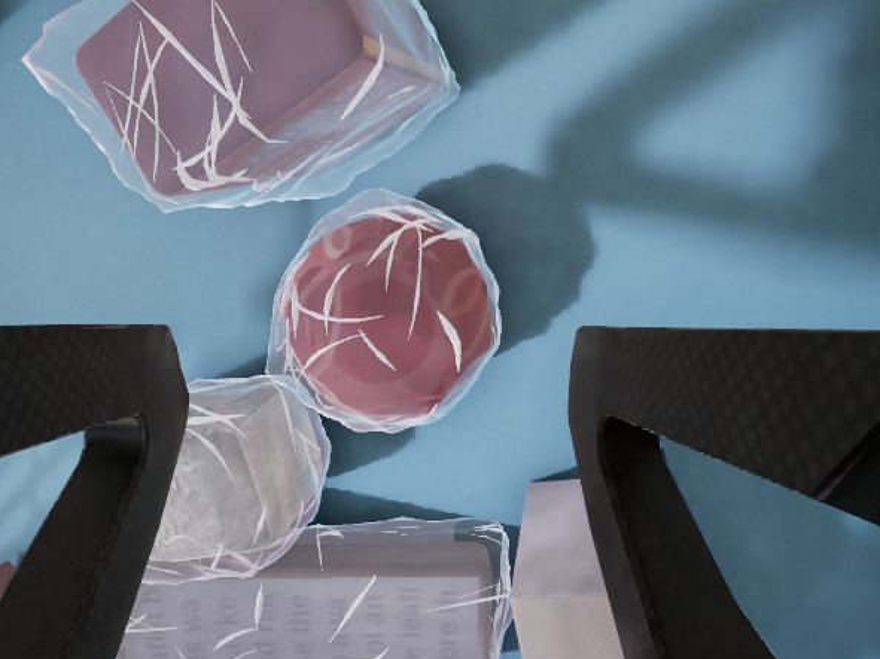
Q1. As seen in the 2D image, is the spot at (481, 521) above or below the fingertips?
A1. Below.

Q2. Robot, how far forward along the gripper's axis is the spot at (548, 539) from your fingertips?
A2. Approx. 22 mm.

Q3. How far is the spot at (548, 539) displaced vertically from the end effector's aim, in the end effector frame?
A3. Down: 43 mm.

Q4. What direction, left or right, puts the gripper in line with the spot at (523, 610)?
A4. Right.

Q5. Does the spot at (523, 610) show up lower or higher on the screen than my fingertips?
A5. Lower.

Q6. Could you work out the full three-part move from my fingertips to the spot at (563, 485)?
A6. Right: 36 mm, down: 44 mm and forward: 40 mm.

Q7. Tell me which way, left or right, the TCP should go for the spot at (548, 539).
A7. Right.

